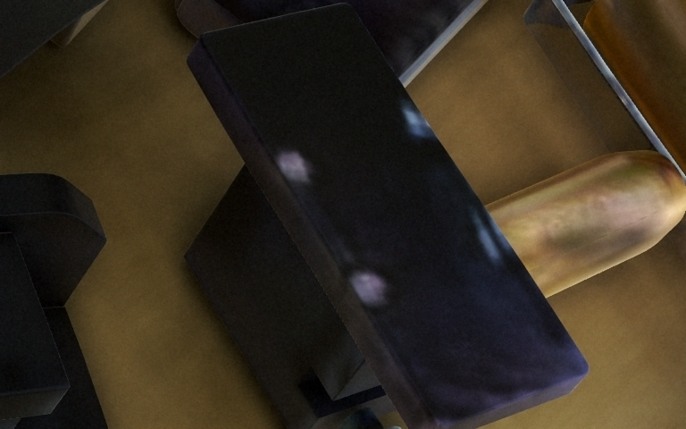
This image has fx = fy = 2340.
(1) How far from the camera would you say the dark block @ (348,158) is?
A) 0.504 meters B) 0.233 meters C) 1.088 meters D) 0.108 meters
Solution: A
(2) Which one is more in the foreground, the spot at (33,340) or the spot at (595,37)?
A) the spot at (595,37) B) the spot at (33,340)
Solution: B
(3) distance from camera to the spot at (482,137)?
A) 2.305 meters B) 0.596 meters C) 1.172 meters D) 0.303 meters
Solution: B
(4) From the camera's point of view, is the spot at (13,155) more than 1 meter away?
A) Yes B) No
Solution: B
(5) Out of the spot at (268,392) and the spot at (440,118), which is closer in?
A) the spot at (268,392) B) the spot at (440,118)
Solution: A
(6) Determine whether the spot at (170,179) is located at a distance greater than 0.8 meters from the camera.
A) No B) Yes
Solution: A
